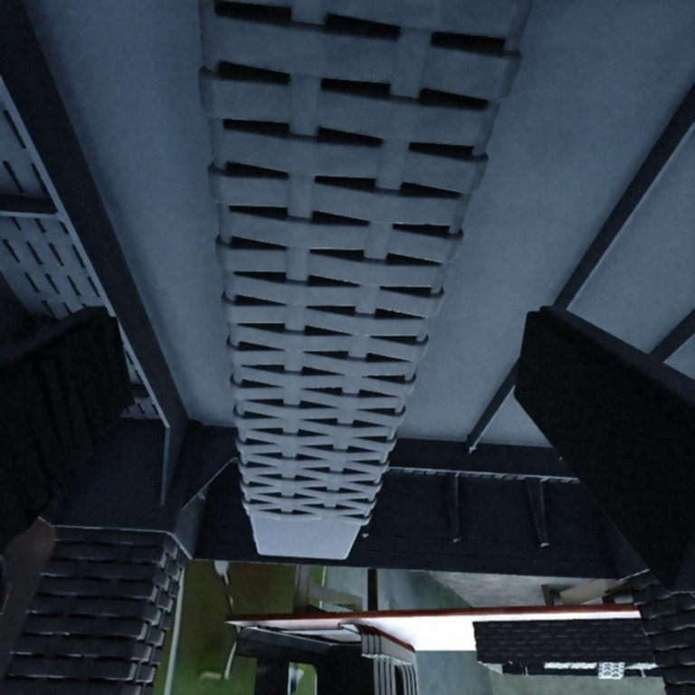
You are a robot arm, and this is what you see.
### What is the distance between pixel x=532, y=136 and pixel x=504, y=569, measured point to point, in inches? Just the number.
11.7

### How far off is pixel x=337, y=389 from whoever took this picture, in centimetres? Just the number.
14.6

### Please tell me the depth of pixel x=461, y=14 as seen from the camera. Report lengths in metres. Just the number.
0.071

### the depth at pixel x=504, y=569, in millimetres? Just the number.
323

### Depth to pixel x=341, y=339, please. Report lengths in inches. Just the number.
5.0

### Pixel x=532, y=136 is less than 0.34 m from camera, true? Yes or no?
Yes.

